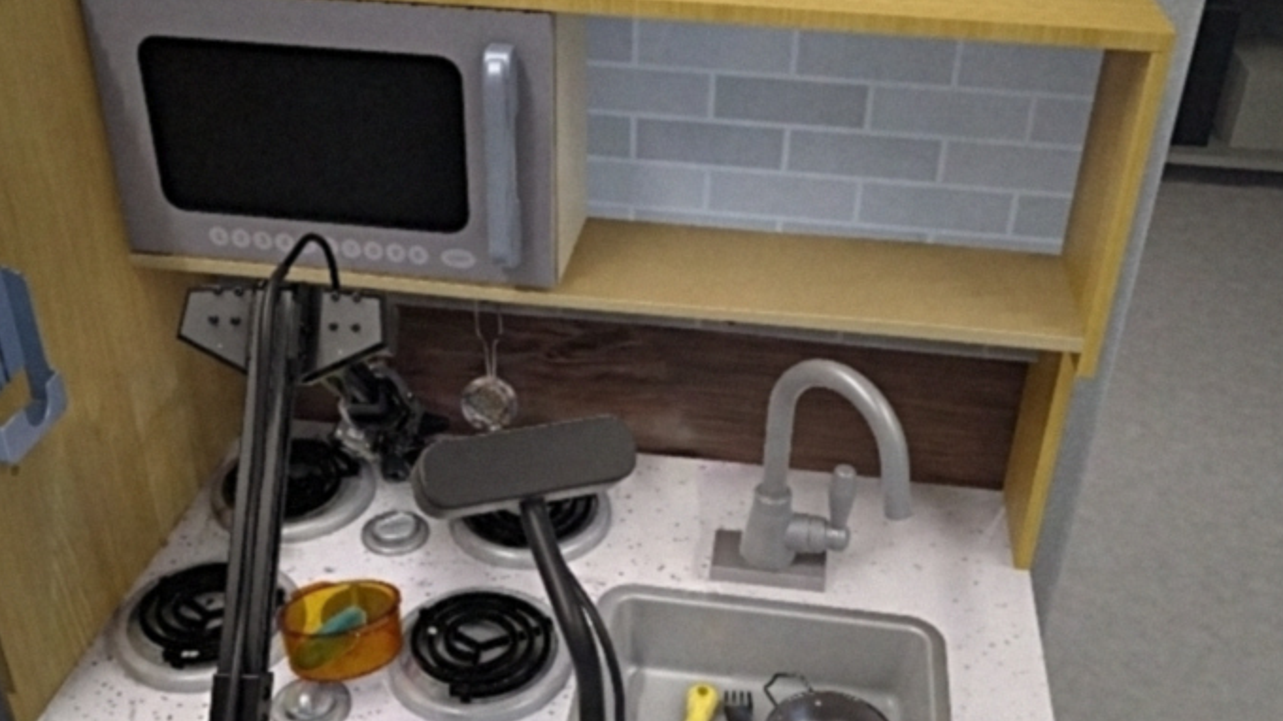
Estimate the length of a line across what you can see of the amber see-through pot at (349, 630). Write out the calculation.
Actual span: about 8.1 cm
Edge pixels: (281, 634), (401, 628)
Span in the image = sqrt((401 - 281)^2 + (634 - 628)^2) = 120 px
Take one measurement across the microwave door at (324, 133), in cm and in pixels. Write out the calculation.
Actual span: about 31.0 cm
Edge pixels: (105, 119), (554, 149)
Span in the image = sqrt((554 - 105)^2 + (149 - 119)^2) = 450 px
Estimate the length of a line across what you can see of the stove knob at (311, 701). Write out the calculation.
Actual span: about 3.8 cm
Edge pixels: (281, 701), (337, 701)
Span in the image = 337 - 281 = 56 px
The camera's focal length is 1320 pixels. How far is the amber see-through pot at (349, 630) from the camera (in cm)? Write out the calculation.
Distance from the camera = focal length * actual span / span in the image = 1320 * 8.1 / 120 = 89.1 cm
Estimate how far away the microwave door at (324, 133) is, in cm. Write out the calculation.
Distance from the camera = focal length * actual span / span in the image = 1320 * 31.0 / 450 = 90.9 cm
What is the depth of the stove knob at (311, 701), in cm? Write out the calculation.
Distance from the camera = focal length * actual span / span in the image = 1320 * 3.8 / 56 = 89.6 cm
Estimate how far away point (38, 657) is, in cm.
88.8
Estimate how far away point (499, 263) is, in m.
0.890
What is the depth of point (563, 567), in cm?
51.3
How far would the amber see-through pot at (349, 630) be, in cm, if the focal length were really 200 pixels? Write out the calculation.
Distance from the camera = focal length * actual span / span in the image = 200 * 8.1 / 120 = 13.5 cm
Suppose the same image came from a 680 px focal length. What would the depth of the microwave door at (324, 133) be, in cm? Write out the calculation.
Distance from the camera = focal length * actual span / span in the image = 680 * 31.0 / 450 = 46.8 cm
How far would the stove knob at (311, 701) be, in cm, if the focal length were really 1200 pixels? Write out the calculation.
Distance from the camera = focal length * actual span / span in the image = 1200 * 3.8 / 56 = 81.4 cm
